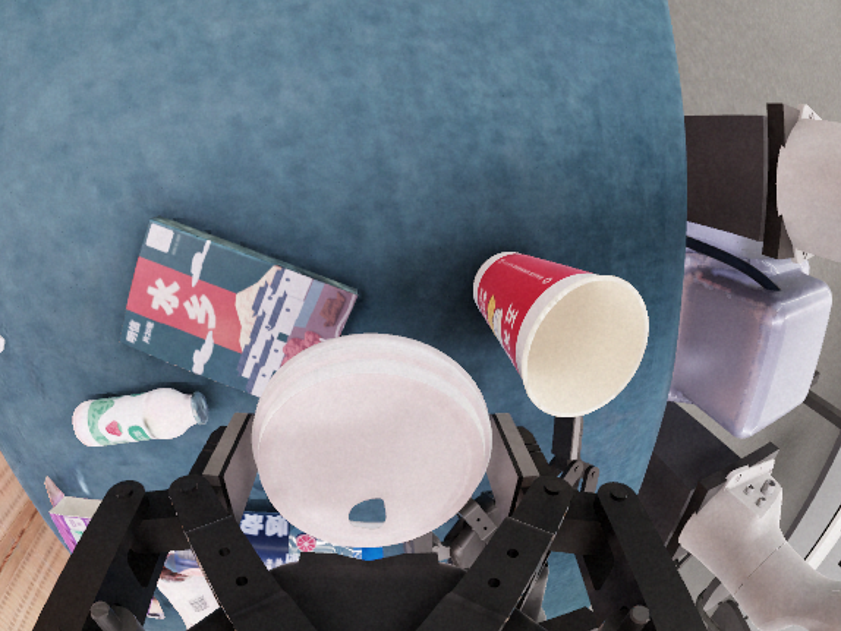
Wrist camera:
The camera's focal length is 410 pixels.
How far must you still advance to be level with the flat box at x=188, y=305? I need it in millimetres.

approx. 120 millimetres

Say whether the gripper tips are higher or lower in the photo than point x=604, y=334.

lower

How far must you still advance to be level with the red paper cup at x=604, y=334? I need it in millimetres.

approx. 84 millimetres

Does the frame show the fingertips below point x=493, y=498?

no

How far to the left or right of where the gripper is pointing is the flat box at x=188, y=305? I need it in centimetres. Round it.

12 centimetres to the left

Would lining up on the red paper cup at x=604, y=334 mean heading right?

yes

